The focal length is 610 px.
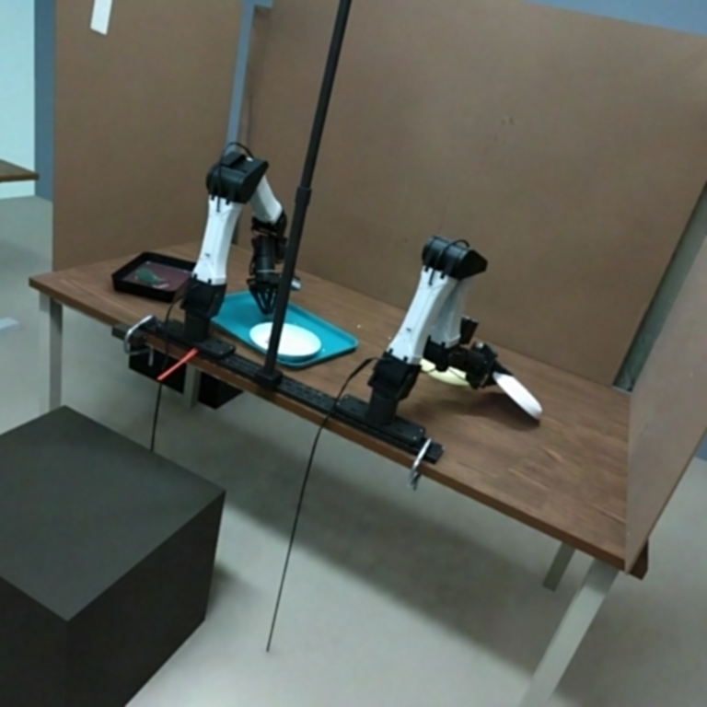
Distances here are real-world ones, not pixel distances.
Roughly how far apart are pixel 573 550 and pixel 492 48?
5.086ft

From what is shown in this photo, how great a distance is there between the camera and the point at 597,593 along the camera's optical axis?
1241mm

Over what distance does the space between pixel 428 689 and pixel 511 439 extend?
2.444 feet

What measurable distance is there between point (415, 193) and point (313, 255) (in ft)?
1.425

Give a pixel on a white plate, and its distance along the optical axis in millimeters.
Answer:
[506, 385], 1476 millimeters

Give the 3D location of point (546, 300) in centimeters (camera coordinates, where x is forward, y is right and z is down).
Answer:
(185.2, 58.1, -16.0)

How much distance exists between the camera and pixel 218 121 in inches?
82.36

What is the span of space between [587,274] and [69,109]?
57.95 inches

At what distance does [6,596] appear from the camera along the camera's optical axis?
115.0 cm

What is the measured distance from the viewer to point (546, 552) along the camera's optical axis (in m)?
2.252

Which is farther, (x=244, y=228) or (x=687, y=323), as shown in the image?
(x=244, y=228)

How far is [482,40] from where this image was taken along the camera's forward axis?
171.1 cm

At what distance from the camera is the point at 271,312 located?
1.648m

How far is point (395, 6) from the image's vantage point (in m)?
1.786

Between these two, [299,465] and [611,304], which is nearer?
[611,304]

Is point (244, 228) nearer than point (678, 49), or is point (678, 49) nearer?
point (678, 49)

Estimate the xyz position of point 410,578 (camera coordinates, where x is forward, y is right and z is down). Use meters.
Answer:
(1.987, 0.183, 0.728)

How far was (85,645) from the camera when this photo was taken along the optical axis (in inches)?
46.05
